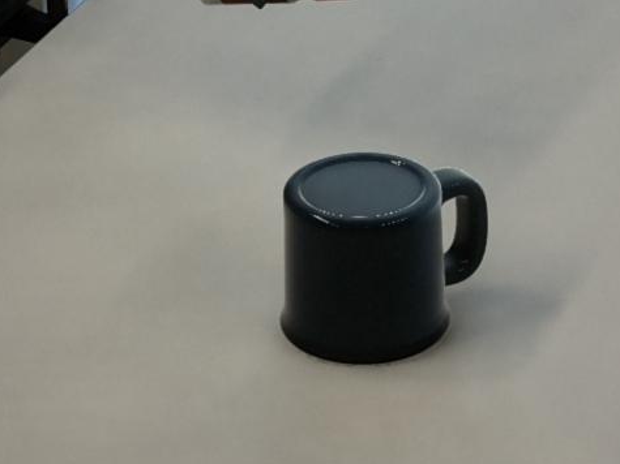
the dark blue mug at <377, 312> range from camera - 2.10 m.
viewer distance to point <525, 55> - 2.48 m.
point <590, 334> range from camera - 2.14 m.
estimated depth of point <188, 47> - 2.51 m.
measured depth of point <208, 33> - 2.53 m.
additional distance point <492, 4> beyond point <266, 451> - 0.52 m.
